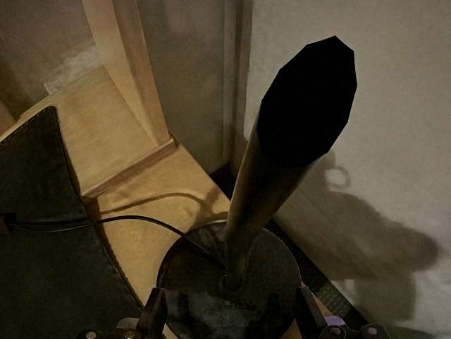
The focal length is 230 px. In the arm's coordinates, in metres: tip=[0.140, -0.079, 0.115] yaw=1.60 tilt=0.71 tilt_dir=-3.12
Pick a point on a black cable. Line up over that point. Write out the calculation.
Black cable: pixel (5, 223)
Spot straight below the gripper: (229, 293)
Gap right in the picture ≈ -0.248 m
Gap up in the picture ≈ 0.033 m
Picture right, in the arm's axes = (cos(yaw), sin(yaw)) = (cos(1.60), sin(1.60)) = (-0.029, 1.000)
Picture up, in the arm's axes = (-sin(yaw), cos(yaw)) = (-1.000, -0.029)
Move = gap right × picture right + gap up × picture up = -0.248 × (-0.029, 1.000) + 0.033 × (-1.000, -0.029) = (-0.026, -0.249) m
New position = tip + move = (0.140, -0.079) + (-0.026, -0.249) = (0.114, -0.328) m
Length of the move = √((-0.026)² + (-0.249)²) = 0.250 m
Lined up to begin with (within 0.02 m)? 0.250 ≥ 0.02, so no
